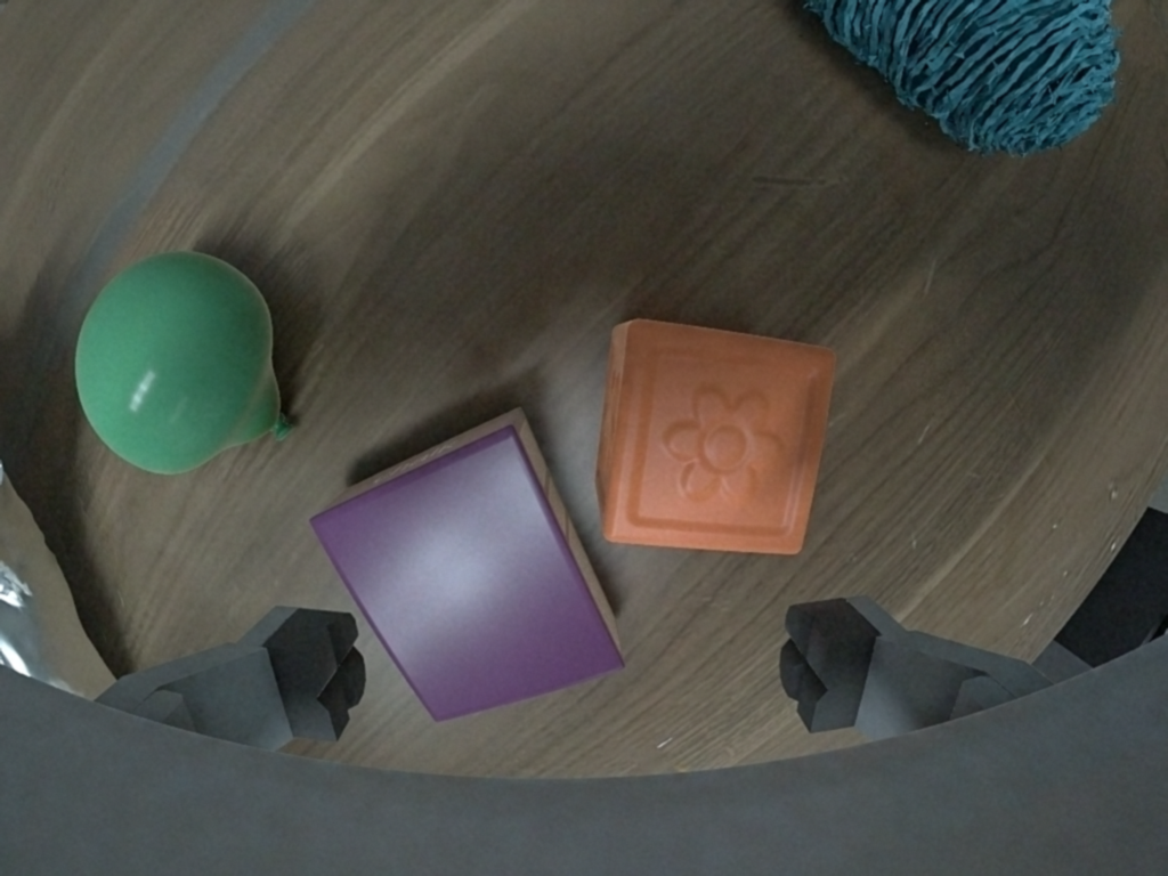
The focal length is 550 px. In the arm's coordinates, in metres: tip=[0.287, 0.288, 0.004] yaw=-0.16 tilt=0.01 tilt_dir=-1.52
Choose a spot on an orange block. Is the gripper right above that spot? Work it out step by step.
Orange block: at (729, 472)
Going straight down, the gripper lands at: (570, 493)
Error right in the image ≈ 0.039 m
Error up in the image ≈ 0.020 m
Image right, in the arm's axes = (cos(yaw), sin(yaw)) = (cos(-0.16), sin(-0.16)) = (0.987, -0.159)
Image up, in the arm's axes = (-sin(yaw), cos(yaw)) = (0.159, 0.987)
Move = error right · image right + error up · image up = 0.039 · (0.987, -0.159) + 0.020 · (0.159, 0.987) = (0.042, 0.014) m
Goal = tip + move = (0.287, 0.288) + (0.042, 0.014) = (0.329, 0.302) m
Distance to move = √(0.042² + 0.014²) = 0.044 m
Lined up (within 0.02 m)? 0.044 ≥ 0.02, so no
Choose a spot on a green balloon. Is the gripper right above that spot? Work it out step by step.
Green balloon: at (178, 376)
Going straight down, the gripper lands at: (570, 493)
Error right in the image ≈ -0.102 m
Error up in the image ≈ 0.049 m
Image right, in the arm's axes = (cos(yaw), sin(yaw)) = (cos(-0.16), sin(-0.16)) = (0.987, -0.159)
Image up, in the arm's axes = (-sin(yaw), cos(yaw)) = (0.159, 0.987)
Move = error right · image right + error up · image up = -0.102 · (0.987, -0.159) + 0.049 · (0.159, 0.987) = (-0.093, 0.065) m
Goal = tip + move = (0.287, 0.288) + (-0.093, 0.065) = (0.194, 0.353) m
Distance to move = √((-0.093)² + 0.065²) = 0.113 m
Lined up (within 0.02 m)? 0.113 ≥ 0.02, so no
